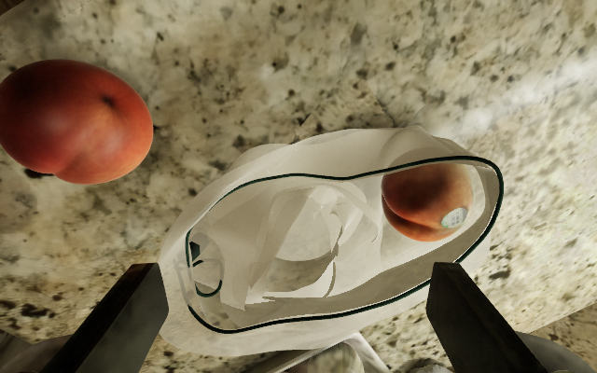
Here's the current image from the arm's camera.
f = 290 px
distance from the red fruit near <115, 129> to the point at <13, 87>? Answer: 3.9 cm
Roughly how far is the point at <62, 89> from the point at <215, 30> in the actual scene? Answer: 8.5 cm
The red fruit near <115, 129> — depth? Answer: 13.7 cm
